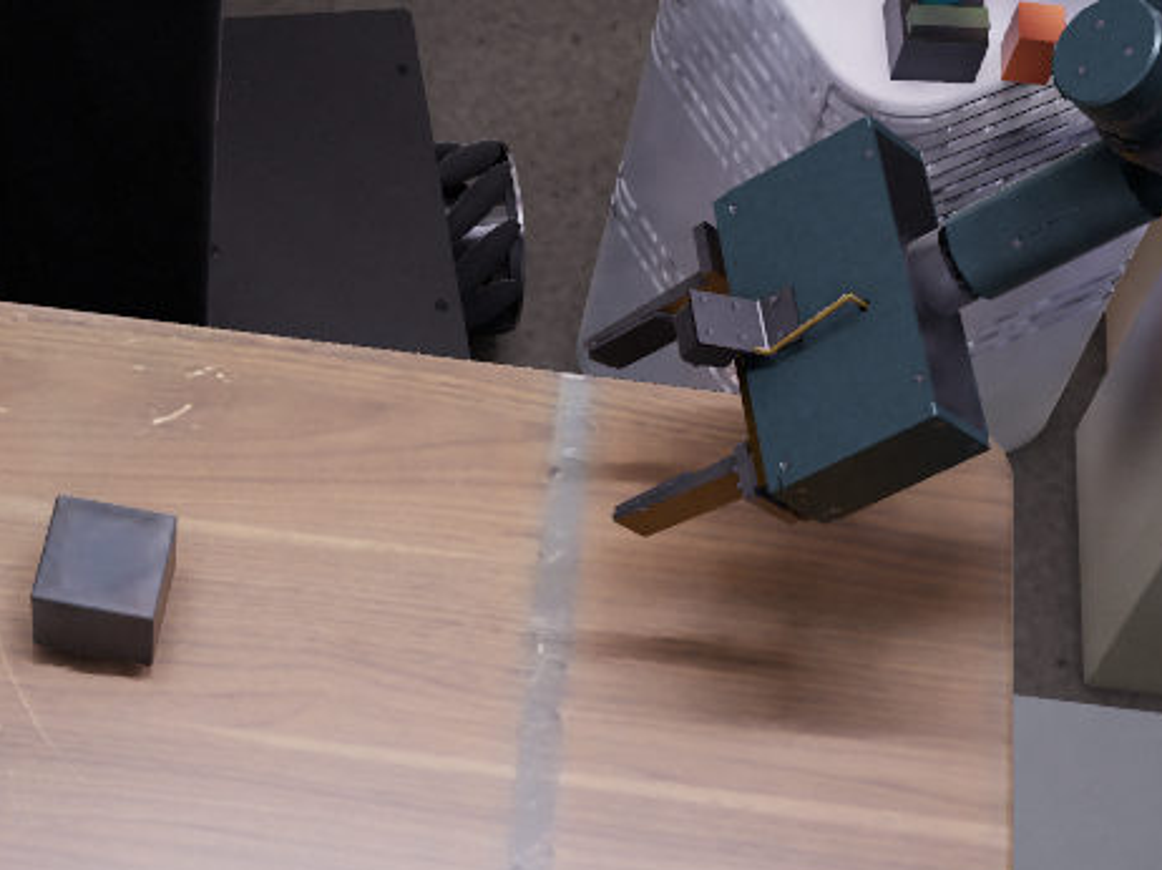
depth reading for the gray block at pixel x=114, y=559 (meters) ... 1.4
